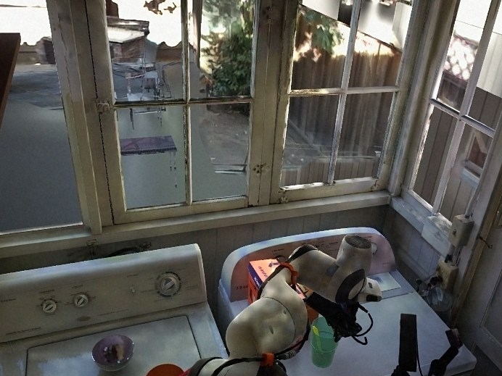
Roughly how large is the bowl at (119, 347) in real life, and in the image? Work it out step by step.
Physical span ~ 12.5 cm
Edge pixels: (98, 367), (128, 337)
Span in the image = sqrt((128 - 98)**2 + (367 - 337)**2) = 42 px
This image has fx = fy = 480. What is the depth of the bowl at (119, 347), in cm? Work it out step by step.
Distance from the camera = focal length * physical span / span in the image = 480 * 12.5 / 42 = 142.9 cm
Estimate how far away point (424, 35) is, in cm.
187.7
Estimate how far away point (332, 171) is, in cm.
208.0
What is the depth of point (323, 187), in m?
2.107
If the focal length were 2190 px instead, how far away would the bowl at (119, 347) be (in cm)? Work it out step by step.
Distance from the camera = focal length * physical span / span in the image = 2190 * 12.5 / 42 = 651.8 cm
